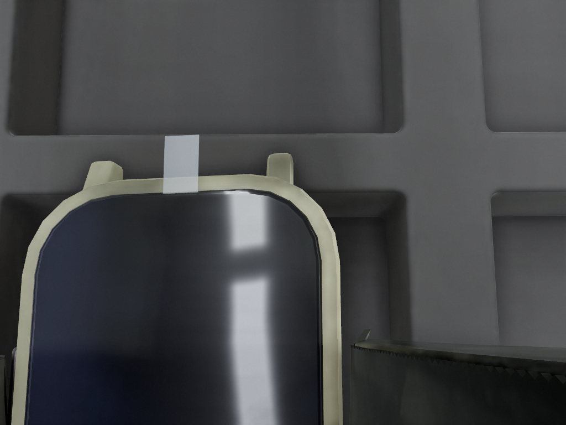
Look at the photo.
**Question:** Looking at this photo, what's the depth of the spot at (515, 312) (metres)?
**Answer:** 0.117 m

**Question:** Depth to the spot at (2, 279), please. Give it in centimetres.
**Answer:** 10.0 cm

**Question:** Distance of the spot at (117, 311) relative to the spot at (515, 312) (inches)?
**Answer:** 2.8 in

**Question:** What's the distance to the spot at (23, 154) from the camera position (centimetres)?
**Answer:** 10.1 cm

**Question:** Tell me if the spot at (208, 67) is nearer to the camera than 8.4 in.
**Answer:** yes

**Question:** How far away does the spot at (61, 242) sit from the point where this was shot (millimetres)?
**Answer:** 83 mm

